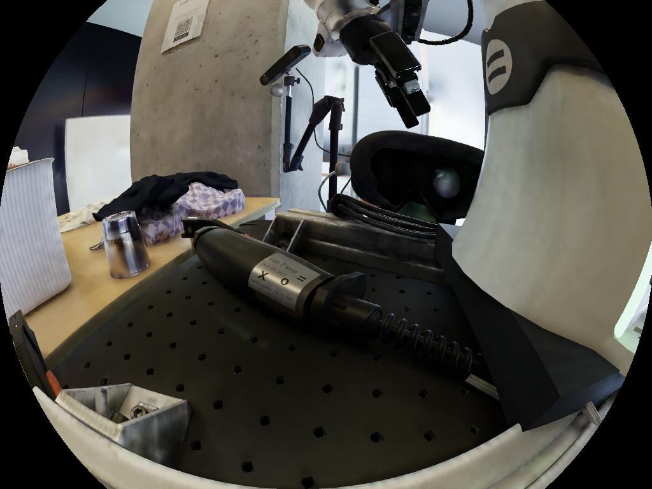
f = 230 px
From the black cylinder at (314, 296) to the black shirt at (161, 190) it is 13.0 inches.
By my estimate, the steel cup at (117, 243) is 7.2 inches from the camera.
The black cylinder at (314, 296) sits 5.3 inches from the camera.
In this image, the depth of the black shirt at (161, 190) is roughly 11.6 inches.
Looking through the camera, the spot at pixel (464, 319) is about 5.7 inches away.
From where the picture was taken, the spot at pixel (192, 39) is about 18.9 inches away.
